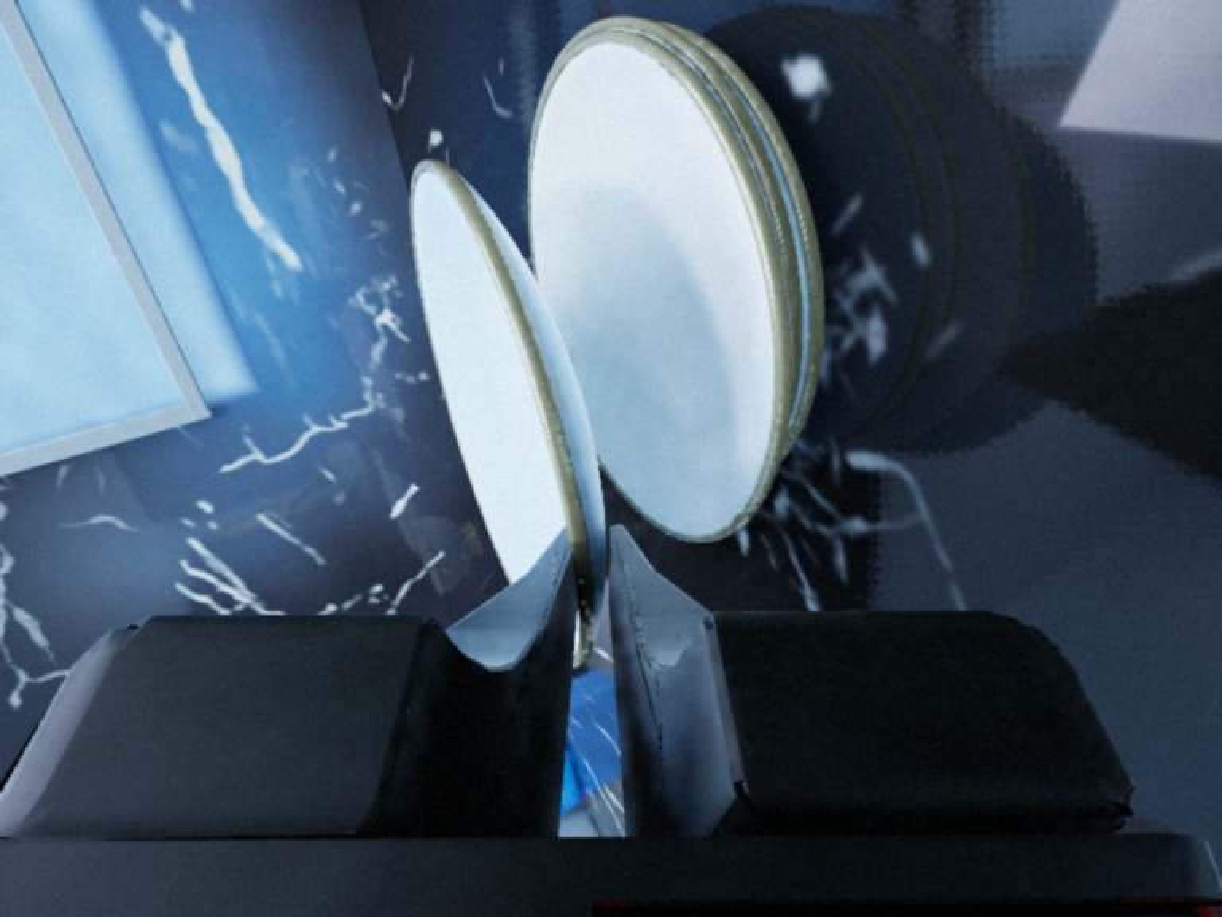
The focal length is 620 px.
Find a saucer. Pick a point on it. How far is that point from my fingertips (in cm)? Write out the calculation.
Where the fingertips would meet: pixel (591, 520), depth: about 14.5 cm
Saucer: pixel (619, 187), depth: about 19.2 cm
Ahead = object depth - fingertip depth = 19.2 - 14.5 = 4.7 cm
Right of the fingertips: about 0.7 cm
Down from the fingertips: about -9.8 cm
Total distance = sqrt(ahead^2 + right^2 + down^2) = sqrt(4.7^2 + 0.7^2 + (-9.8)^2) = 10.9 cm
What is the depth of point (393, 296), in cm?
51.5
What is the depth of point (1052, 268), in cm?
12.0
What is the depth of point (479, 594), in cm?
65.8
